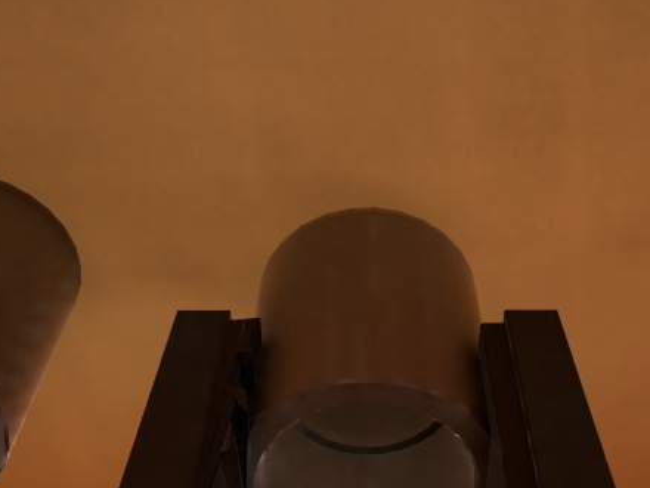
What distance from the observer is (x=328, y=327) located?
0.108 m

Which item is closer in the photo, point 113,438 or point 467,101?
point 467,101

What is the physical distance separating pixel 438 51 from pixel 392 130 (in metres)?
0.014

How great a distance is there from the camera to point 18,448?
0.173 meters

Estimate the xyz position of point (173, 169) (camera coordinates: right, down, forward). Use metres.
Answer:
(-0.023, -0.011, 0.140)

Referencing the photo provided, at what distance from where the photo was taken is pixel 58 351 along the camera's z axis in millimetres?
160

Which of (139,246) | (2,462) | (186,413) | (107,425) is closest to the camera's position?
(186,413)

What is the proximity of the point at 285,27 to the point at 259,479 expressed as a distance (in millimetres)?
60

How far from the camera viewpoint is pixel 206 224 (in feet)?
0.477

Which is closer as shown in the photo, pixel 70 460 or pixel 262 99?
pixel 262 99

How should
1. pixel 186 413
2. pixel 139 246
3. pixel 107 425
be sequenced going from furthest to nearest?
pixel 107 425, pixel 139 246, pixel 186 413

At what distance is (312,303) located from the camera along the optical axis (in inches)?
4.48

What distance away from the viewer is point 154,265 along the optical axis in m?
0.150

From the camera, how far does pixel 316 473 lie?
124mm

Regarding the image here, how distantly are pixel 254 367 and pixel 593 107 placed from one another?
6.1 centimetres

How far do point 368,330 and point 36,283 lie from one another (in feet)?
0.174

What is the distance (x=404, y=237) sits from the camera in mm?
125

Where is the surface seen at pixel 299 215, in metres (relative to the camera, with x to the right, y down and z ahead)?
(-0.004, -0.004, 0.144)

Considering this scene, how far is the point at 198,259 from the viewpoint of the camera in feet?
0.489

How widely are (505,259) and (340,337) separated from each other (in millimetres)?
49

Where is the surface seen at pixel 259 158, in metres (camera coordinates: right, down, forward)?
(-0.010, -0.013, 0.139)

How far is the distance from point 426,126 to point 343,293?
34 millimetres

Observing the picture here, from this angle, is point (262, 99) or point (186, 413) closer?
point (186, 413)
